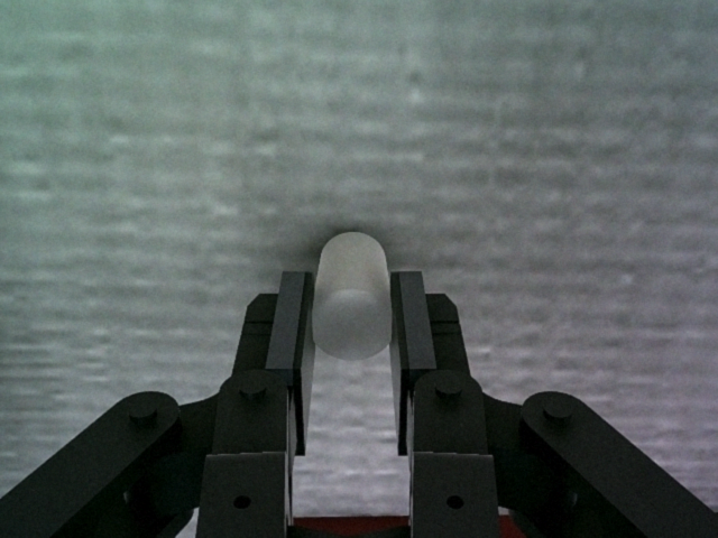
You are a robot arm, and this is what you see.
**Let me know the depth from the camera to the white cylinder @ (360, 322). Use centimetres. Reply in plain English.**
From the lens, the white cylinder @ (360, 322) is about 18.0 centimeters away.

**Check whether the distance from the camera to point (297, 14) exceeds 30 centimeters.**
no

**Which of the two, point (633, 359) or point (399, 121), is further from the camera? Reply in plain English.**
In this photo, of point (633, 359) and point (399, 121), the more distant one is point (633, 359).

